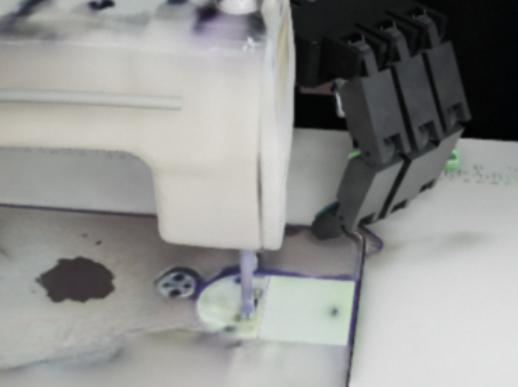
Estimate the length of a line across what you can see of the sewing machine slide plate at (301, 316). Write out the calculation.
True span ≈ 5.6 cm
Edges: (264, 307), (351, 313)
Span in pixels = √((351 − 264)² + (313 − 307)²) = 87 px
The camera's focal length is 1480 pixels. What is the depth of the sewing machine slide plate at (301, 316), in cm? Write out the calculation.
Distance = focal length × true span ÷ span in pixels = 1480 × 5.6 ÷ 87 = 95.3 cm
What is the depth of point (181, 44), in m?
0.788
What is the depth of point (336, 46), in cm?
91.6
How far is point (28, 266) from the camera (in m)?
0.976
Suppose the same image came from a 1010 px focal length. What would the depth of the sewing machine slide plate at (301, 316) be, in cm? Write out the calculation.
Distance = focal length × true span ÷ span in pixels = 1010 × 5.6 ÷ 87 = 65.0 cm
